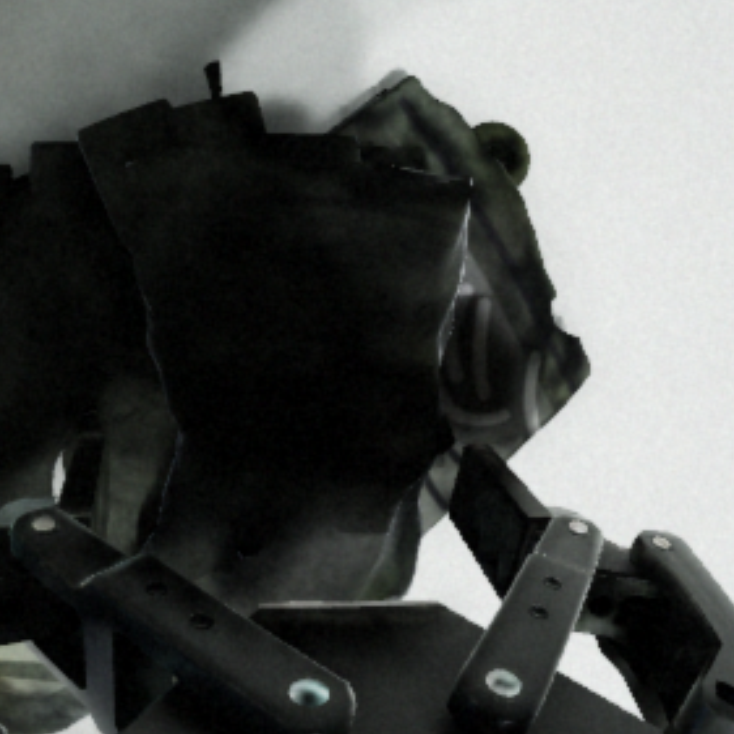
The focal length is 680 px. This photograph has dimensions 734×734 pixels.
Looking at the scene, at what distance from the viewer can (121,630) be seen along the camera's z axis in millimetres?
82

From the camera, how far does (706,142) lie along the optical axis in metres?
0.192

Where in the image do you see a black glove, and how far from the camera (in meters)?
[288,497], 0.150 meters

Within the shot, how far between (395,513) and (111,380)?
0.256 feet

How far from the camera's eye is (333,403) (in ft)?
0.467

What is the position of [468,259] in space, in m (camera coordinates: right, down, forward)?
(0.027, -0.027, 0.173)

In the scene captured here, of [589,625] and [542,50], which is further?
[542,50]

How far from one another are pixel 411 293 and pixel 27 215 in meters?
0.092

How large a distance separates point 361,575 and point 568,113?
0.134 m

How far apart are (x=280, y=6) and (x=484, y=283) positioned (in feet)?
0.280

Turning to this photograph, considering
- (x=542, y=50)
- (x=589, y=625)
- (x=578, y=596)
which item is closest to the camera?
(x=578, y=596)

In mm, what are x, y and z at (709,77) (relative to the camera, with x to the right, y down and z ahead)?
(111, -90, 185)

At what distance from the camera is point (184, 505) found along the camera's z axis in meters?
0.158

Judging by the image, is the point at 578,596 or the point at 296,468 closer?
the point at 578,596

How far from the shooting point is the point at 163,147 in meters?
0.129

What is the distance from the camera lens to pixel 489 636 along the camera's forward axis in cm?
8.8

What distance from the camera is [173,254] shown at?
133mm

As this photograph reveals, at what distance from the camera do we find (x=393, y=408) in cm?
14.8
